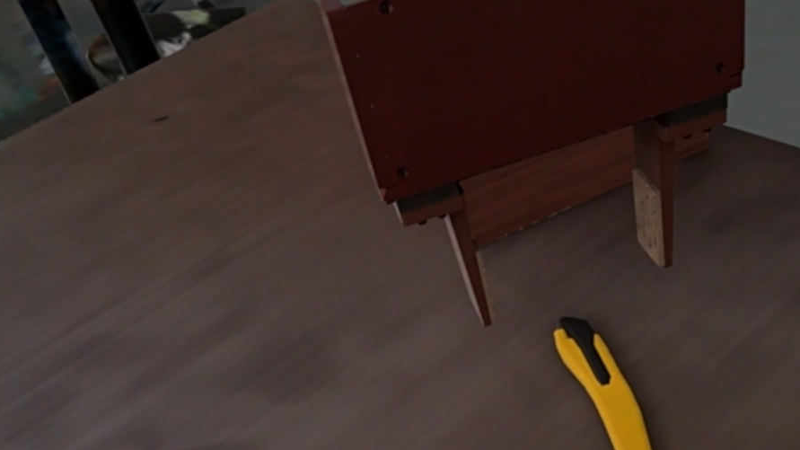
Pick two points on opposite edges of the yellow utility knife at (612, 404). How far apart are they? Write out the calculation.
True span ≈ 1.6 cm
Endpoints: (599, 412), (632, 394)
Apparent span = sqrt((632 - 599)^2 + (412 - 394)^2) = 38 px
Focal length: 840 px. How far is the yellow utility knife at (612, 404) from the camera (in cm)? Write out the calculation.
Distance = focal length * true span / apparent span = 840 * 1.6 / 38 = 35.4 cm
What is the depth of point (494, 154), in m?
0.308
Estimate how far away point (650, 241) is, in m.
0.368
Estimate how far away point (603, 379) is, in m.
0.363
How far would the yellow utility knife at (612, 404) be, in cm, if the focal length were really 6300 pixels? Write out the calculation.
Distance = focal length * true span / apparent span = 6300 * 1.6 / 38 = 265.3 cm
